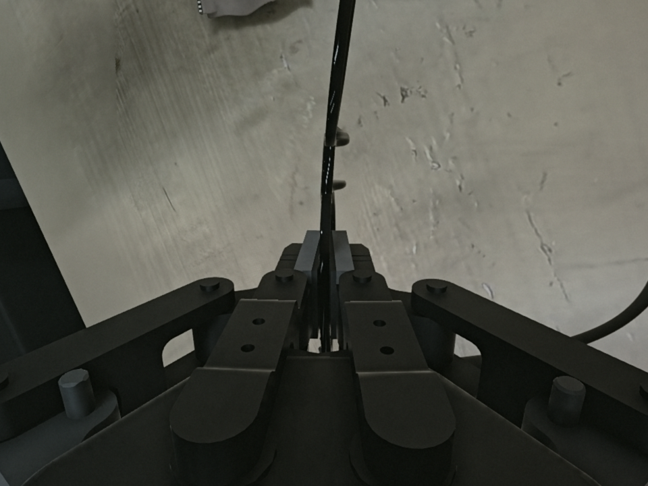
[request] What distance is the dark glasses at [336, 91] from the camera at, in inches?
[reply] Approx. 4.5 in.
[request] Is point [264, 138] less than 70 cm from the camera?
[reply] Yes.
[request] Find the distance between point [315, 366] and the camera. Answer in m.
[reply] Approx. 0.084 m.
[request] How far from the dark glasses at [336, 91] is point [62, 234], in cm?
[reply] Approx. 40.2 cm.
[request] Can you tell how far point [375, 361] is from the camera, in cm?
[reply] Approx. 7.5 cm.
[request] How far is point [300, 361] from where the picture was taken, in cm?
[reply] Approx. 8.5 cm.
